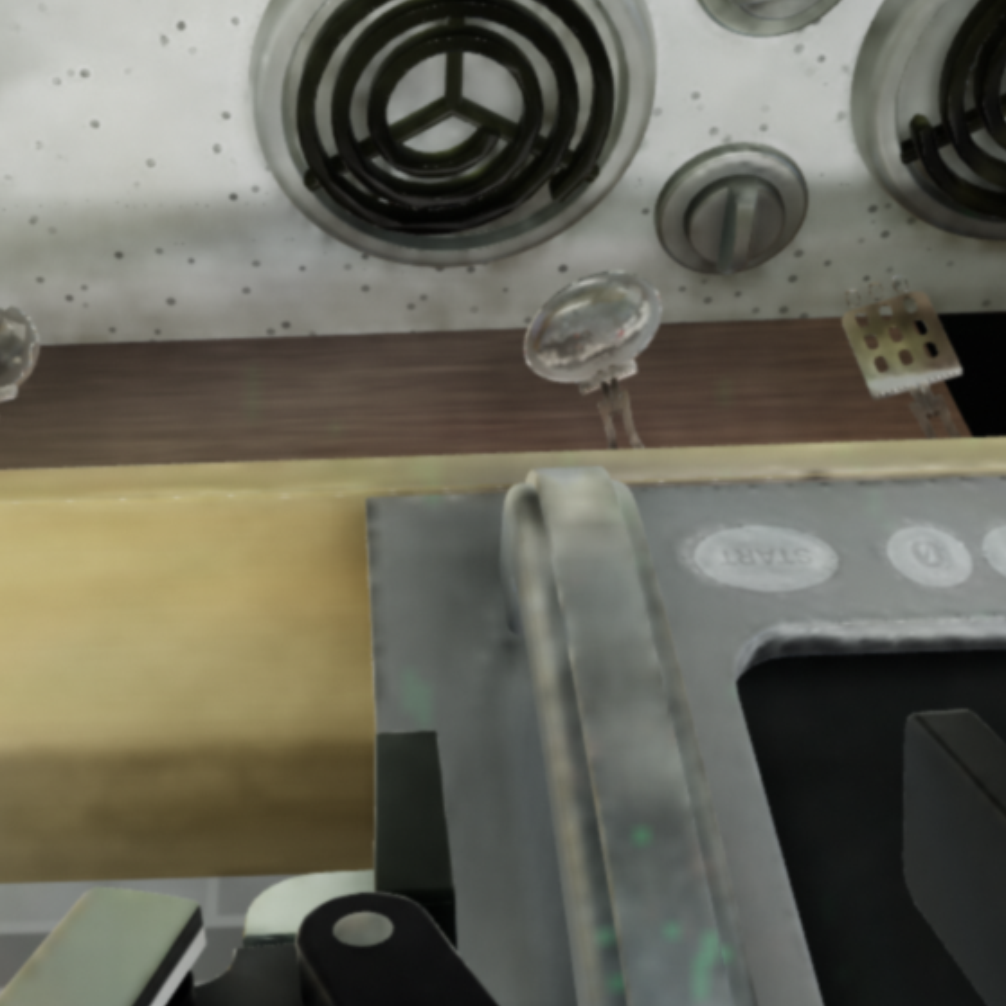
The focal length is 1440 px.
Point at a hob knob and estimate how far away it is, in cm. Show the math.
Location: (729, 209)
Edge pixels: (694, 252), (775, 185)
Span in pixels = √((775 - 694)² + (252 - 185)²) = 105 px
Actual span ≈ 3.6 cm
Distance = focal length × actual span / span in pixels = 1440 × 3.6 / 105 = 49.4 cm
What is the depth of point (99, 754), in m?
0.319
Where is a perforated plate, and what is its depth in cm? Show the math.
Location: (916, 371)
Edge pixels: (867, 384), (953, 350)
Span in pixels = √((953 - 867)² + (384 - 350)²) = 92 px
Actual span ≈ 2.7 cm
Distance = focal length × actual span / span in pixels = 1440 × 2.7 / 92 = 42.3 cm
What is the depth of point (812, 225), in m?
0.525
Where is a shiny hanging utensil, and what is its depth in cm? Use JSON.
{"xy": [618, 303], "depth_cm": 46.1}
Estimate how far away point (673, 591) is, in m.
0.246
